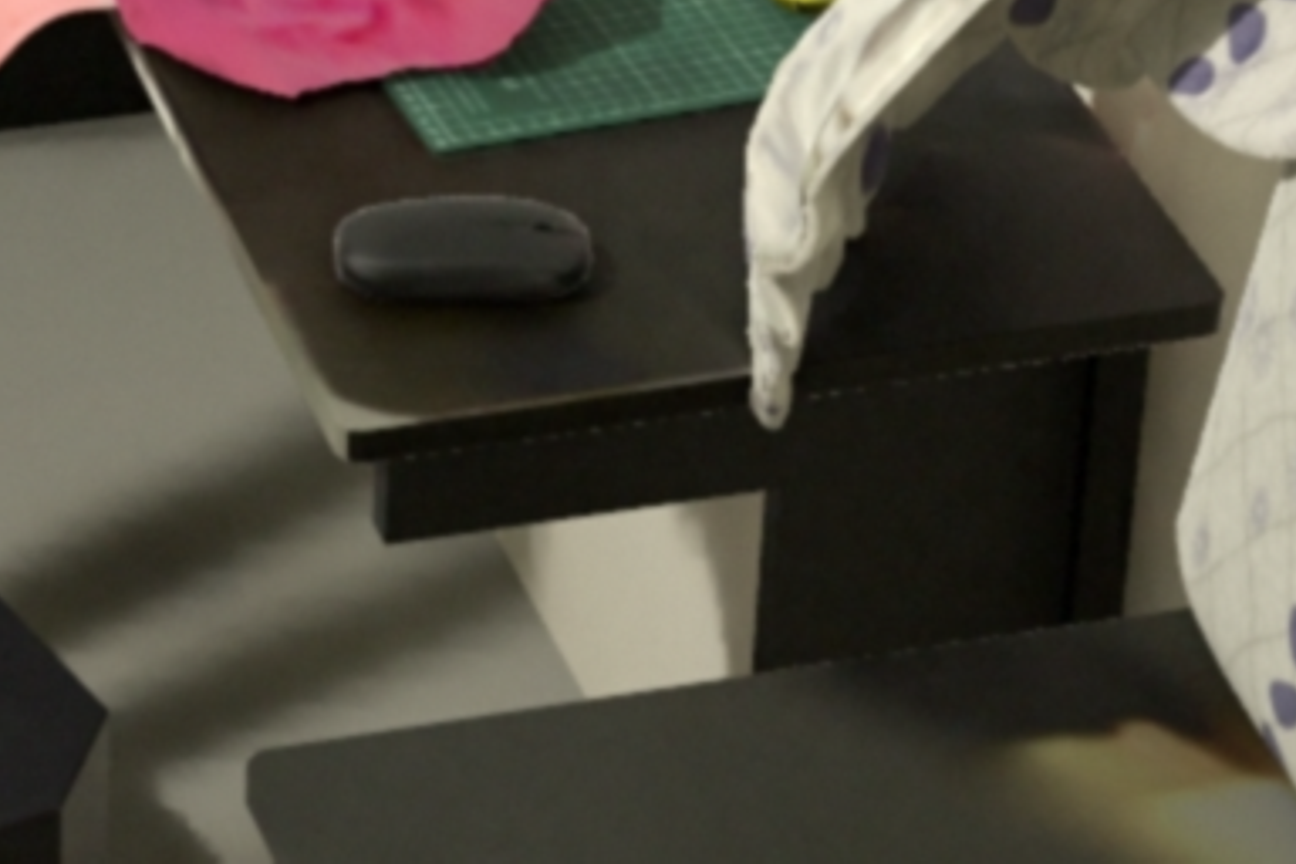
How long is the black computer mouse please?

11 cm

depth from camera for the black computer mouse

302 cm

